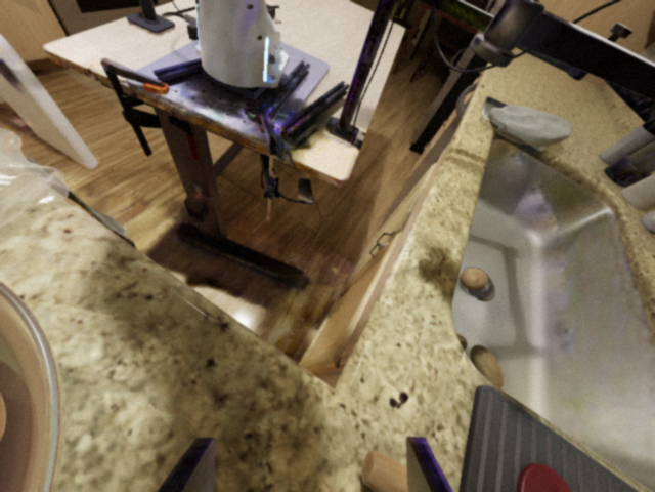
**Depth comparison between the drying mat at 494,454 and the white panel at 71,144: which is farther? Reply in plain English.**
The farther one is the white panel.

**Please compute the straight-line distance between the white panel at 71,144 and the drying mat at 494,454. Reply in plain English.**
About 183.0 cm apart.

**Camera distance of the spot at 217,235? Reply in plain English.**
Close to 110.6 cm.

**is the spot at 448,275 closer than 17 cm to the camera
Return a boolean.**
False

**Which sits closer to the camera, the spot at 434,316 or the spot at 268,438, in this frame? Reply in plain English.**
The spot at 268,438 is nearer the lens.

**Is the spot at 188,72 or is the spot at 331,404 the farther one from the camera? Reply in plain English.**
The spot at 188,72 is further.

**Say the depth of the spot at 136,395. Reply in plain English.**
Maybe 20.3 cm.

